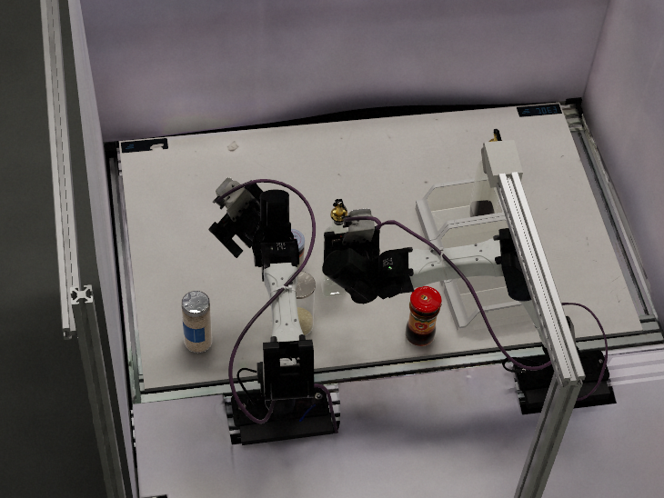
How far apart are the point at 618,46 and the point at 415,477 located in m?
1.15

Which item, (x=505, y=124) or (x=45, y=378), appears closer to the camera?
(x=505, y=124)

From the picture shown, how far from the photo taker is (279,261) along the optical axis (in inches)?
102.31

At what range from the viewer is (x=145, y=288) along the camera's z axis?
10.079 feet

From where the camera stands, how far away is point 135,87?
3.22 metres

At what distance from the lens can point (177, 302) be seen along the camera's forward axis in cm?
305.3

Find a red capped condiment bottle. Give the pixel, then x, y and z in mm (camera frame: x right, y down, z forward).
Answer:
[421,328], at (193, 171, 2958)

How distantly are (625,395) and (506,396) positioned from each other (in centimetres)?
25.8

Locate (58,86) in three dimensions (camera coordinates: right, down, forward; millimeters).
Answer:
(-448, -266, 2258)

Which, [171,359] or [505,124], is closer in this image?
[171,359]

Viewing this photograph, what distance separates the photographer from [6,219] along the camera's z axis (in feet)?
13.52

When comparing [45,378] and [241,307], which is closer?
[241,307]

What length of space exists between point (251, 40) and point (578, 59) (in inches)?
32.39

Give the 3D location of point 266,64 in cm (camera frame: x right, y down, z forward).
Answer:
(-15.5, -43.5, 323.6)

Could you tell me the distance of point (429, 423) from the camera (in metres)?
2.89

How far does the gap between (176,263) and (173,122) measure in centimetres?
41.0

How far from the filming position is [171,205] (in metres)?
3.22

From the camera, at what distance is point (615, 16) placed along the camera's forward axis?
322.7 centimetres
